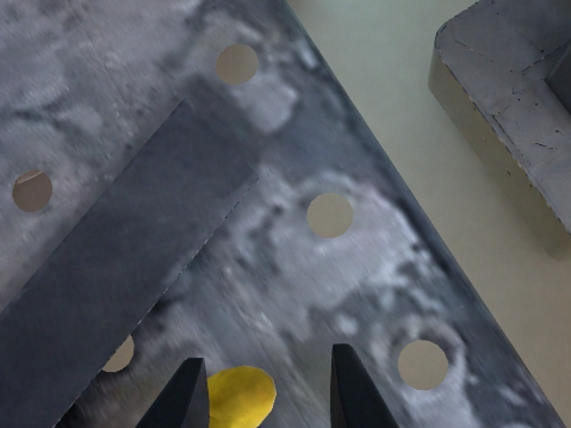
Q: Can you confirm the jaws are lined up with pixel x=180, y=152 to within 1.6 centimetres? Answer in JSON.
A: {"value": false}
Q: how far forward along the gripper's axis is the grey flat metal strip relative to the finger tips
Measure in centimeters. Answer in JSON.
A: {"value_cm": 4.5}
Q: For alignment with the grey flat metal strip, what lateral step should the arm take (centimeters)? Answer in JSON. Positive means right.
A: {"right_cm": -5.3}
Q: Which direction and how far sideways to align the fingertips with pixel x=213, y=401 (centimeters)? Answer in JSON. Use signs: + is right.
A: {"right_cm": -1.4}
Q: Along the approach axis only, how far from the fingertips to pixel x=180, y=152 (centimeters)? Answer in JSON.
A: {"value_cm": 7.5}
